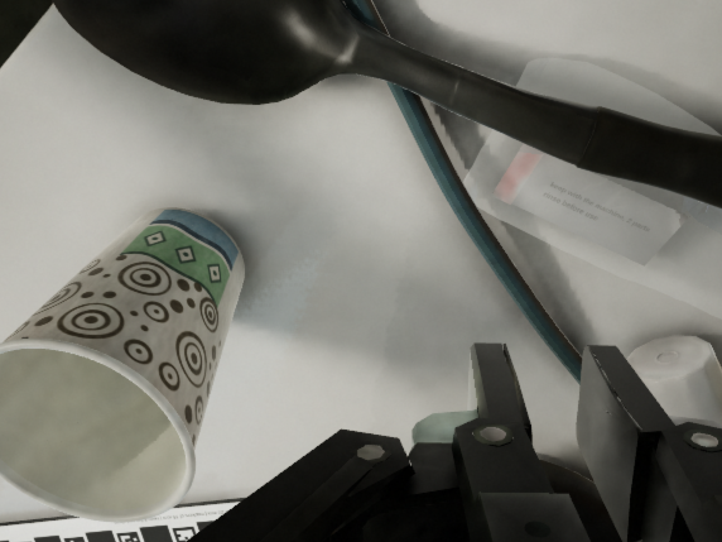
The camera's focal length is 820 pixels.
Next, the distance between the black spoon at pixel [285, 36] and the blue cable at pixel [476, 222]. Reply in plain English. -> Estimated: 10.3 centimetres.
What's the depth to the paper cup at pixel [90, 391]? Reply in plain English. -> 35.0 centimetres.
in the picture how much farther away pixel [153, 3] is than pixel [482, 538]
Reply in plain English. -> That's about 20.0 centimetres.
